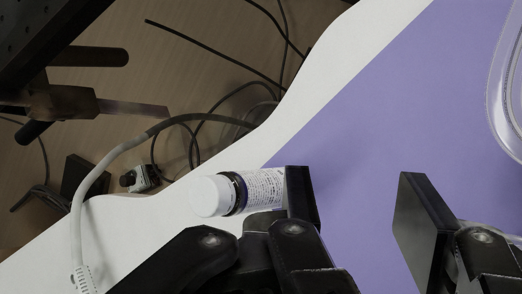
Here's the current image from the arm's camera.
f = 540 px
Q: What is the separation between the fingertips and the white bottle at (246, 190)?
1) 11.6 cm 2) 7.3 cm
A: 1) 11.6 cm
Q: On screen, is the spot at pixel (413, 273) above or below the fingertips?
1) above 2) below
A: 2) below
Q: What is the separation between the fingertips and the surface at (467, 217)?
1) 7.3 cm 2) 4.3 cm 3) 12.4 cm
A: 3) 12.4 cm
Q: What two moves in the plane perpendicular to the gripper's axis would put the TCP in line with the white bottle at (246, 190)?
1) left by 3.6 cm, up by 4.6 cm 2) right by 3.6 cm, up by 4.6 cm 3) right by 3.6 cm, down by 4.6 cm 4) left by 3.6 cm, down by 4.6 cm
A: 4) left by 3.6 cm, down by 4.6 cm
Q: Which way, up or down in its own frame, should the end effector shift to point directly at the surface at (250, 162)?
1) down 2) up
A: 1) down
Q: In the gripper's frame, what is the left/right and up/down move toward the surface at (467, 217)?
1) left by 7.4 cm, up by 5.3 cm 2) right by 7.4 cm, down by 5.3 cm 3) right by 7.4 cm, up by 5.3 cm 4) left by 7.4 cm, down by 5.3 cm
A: 2) right by 7.4 cm, down by 5.3 cm
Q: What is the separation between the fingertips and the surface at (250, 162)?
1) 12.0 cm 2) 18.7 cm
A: 2) 18.7 cm
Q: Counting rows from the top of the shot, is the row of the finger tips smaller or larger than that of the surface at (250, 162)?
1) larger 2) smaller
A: 1) larger
